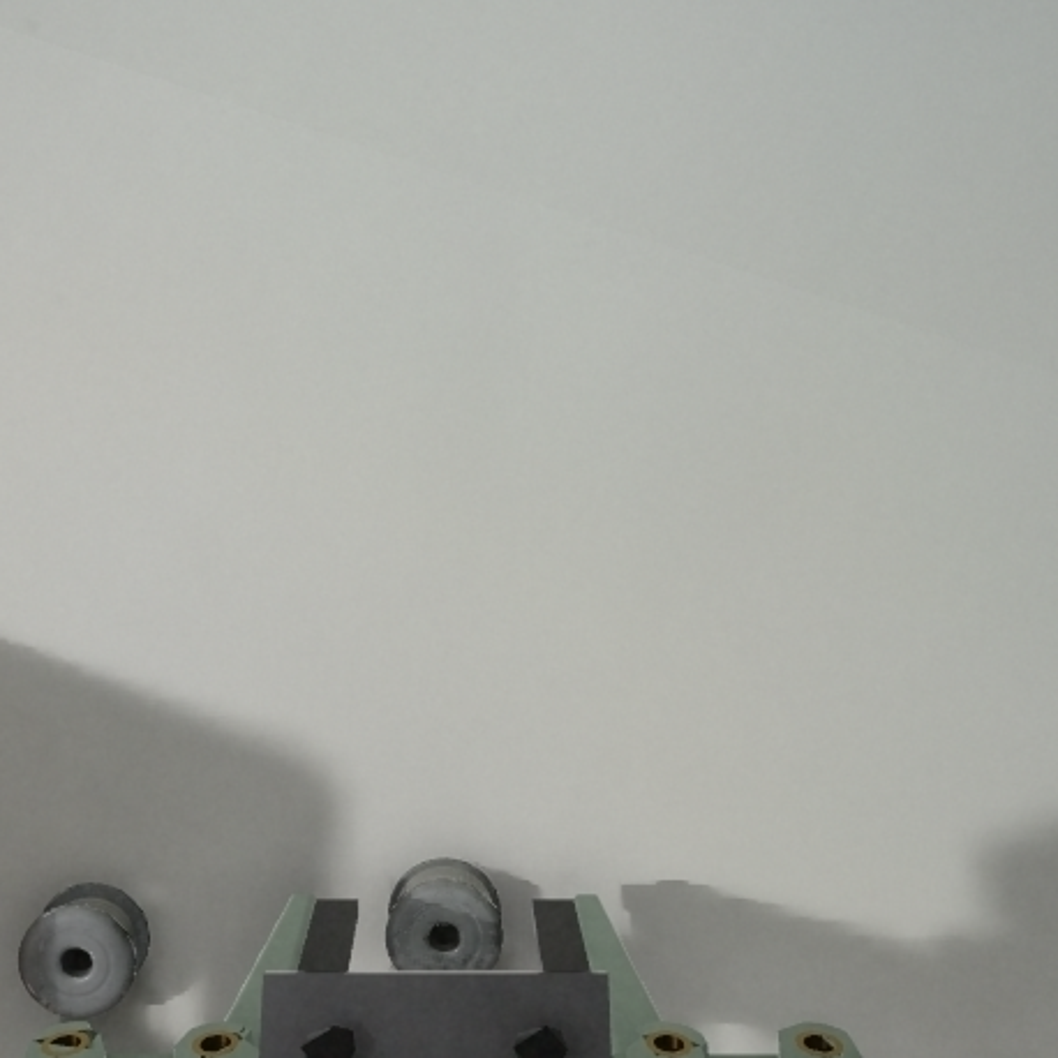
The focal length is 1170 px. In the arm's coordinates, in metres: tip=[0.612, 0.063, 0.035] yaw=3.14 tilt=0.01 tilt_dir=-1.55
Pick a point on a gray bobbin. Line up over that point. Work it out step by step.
Gray bobbin: at (460, 950)
Where the gripper would land: (446, 906)
Gap right in the picture ~ 0.003 m
Gap up in the picture ~ -0.003 m
Picture right, in the arm's axes = (cos(yaw), sin(yaw)) = (cos(3.14), sin(3.14)) = (-1.000, 0.002)
Picture up, in the arm's axes = (-sin(yaw), cos(yaw)) = (-0.002, -1.000)
Move = gap right * picture right + gap up * picture up = 0.003 * (-1.000, 0.002) + (-0.003) * (-0.002, -1.000) = (-0.003, 0.003) m
Target = tip + move = (0.612, 0.063) + (-0.003, 0.003) = (0.609, 0.066) m
Length of the move = sqrt((-0.003)**2 + 0.003**2) = 0.004 m
Lined up already (within 0.02 m)? 0.004 < 0.02, so yes
